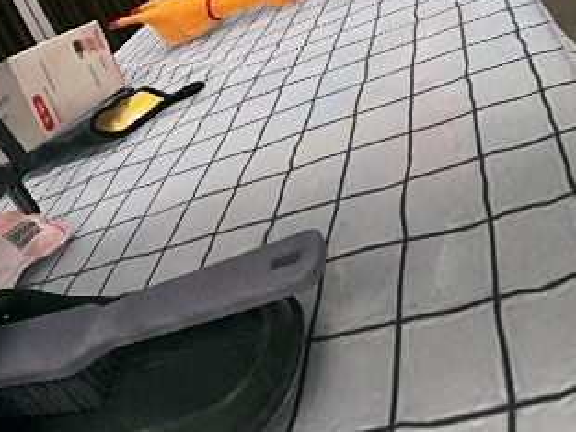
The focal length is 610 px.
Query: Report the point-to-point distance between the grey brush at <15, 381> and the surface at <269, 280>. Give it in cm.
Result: 13.0 cm
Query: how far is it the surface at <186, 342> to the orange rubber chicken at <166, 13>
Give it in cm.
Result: 66.5 cm
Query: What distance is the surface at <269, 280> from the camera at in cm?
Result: 18.7 cm
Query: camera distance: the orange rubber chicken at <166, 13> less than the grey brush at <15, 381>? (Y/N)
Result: N
